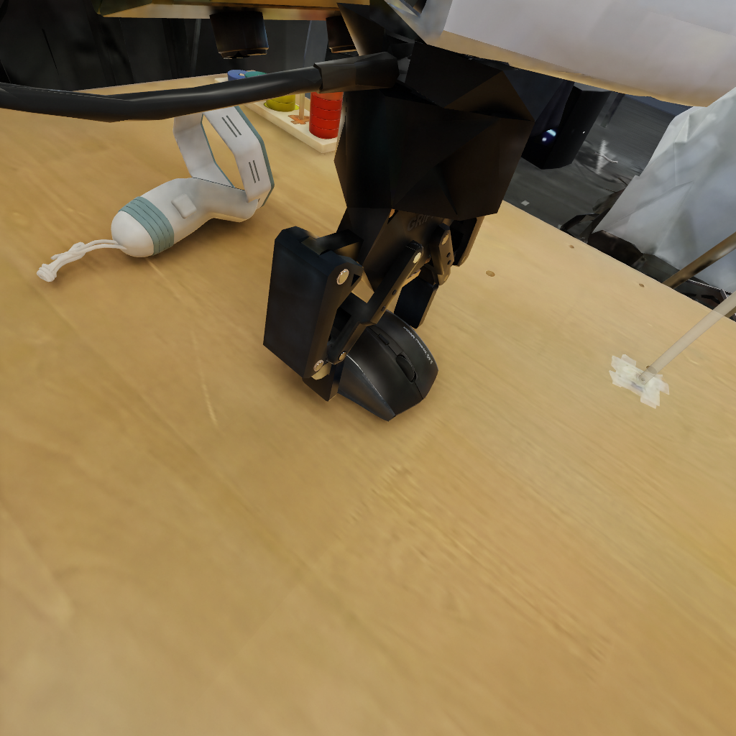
From the lens, pixel (15, 522) is about one hundred eighty millimetres away.
Straight-line distance, the white handheld controller at (144, 232) to pixel (450, 19): two hundred eighty-three millimetres.
The camera is separated from pixel (450, 19) by sixty-four millimetres.
From the camera's viewpoint, the closer of pixel (504, 94) and the white handheld controller at (144, 232) is pixel (504, 94).
The 3D distance between pixel (504, 94) and pixel (15, 522) comes to two hundred sixty-three millimetres.
The distance between the lens and pixel (113, 6) is one hundred twenty-two millimetres.
